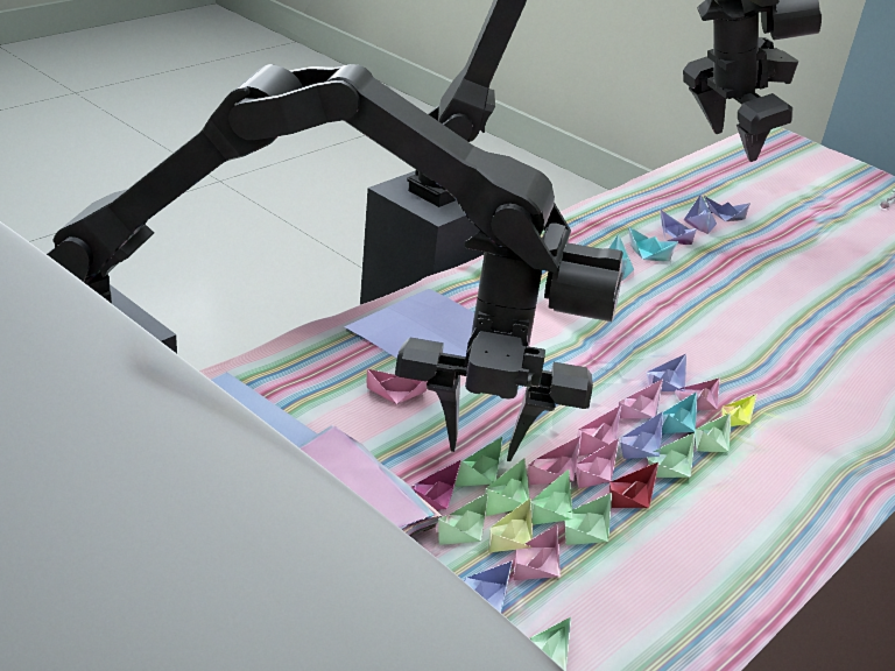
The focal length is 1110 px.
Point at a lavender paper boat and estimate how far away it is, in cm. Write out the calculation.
Pixel: (635, 442)
Opposite edges: (623, 436), (661, 434)
Size in pixels = √((661 - 623)² + (436 - 434)²) = 38 px
Actual size ≈ 3.9 cm
Distance = focal length · actual size / size in pixels = 1110 · 3.9 / 38 = 113.9 cm
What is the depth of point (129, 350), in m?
0.70
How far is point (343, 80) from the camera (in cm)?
97.1
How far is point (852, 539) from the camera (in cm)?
106.6
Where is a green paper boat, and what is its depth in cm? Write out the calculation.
Pixel: (477, 464)
Opposite edges: (464, 459), (498, 464)
Size in pixels = √((498 - 464)² + (464 - 459)²) = 34 px
Actual size ≈ 3.5 cm
Distance = focal length · actual size / size in pixels = 1110 · 3.5 / 34 = 114.3 cm
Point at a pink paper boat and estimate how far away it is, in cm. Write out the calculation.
Pixel: (547, 552)
Opposite edges: (516, 553), (559, 551)
Size in pixels = √((559 - 516)² + (553 - 551)²) = 43 px
Actual size ≈ 3.9 cm
Distance = focal length · actual size / size in pixels = 1110 · 3.9 / 43 = 100.7 cm
